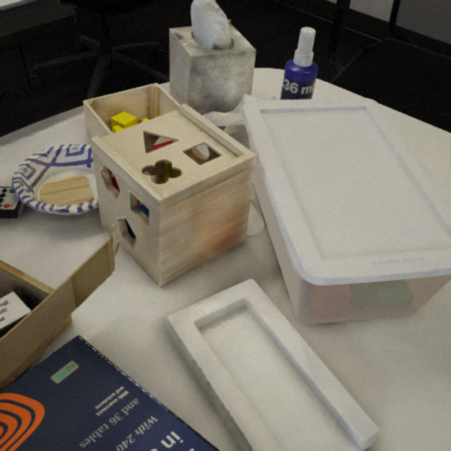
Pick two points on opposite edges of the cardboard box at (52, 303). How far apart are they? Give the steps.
Real size ≈ 8.4 cm
Edge pixels: (18, 269), (72, 323)
Size in the image = √((72 − 18)² + (323 − 269)²) = 76 px
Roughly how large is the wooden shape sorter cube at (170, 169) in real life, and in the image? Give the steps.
Real size ≈ 19.4 cm
Edge pixels: (152, 119), (205, 262)
Size in the image = √((205 − 152)² + (262 − 119)²) = 153 px
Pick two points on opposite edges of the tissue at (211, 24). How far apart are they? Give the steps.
Real size ≈ 5.8 cm
Edge pixels: (192, 24), (228, 24)
Size in the image = 228 − 192 = 36 px
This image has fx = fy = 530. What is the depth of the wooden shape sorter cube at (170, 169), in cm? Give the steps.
Depth = focal length × real size ÷ size in the image = 530 × 19.4 ÷ 153 = 67.2 cm
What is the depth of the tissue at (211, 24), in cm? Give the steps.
Depth = focal length × real size ÷ size in the image = 530 × 5.8 ÷ 36 = 85.4 cm
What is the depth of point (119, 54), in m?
2.422
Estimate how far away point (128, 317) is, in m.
0.609
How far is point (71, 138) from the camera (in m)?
0.861
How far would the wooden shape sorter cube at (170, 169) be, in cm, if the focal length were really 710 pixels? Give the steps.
Depth = focal length × real size ÷ size in the image = 710 × 19.4 ÷ 153 = 90.0 cm
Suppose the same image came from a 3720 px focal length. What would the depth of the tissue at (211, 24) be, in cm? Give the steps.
Depth = focal length × real size ÷ size in the image = 3720 × 5.8 ÷ 36 = 599.3 cm
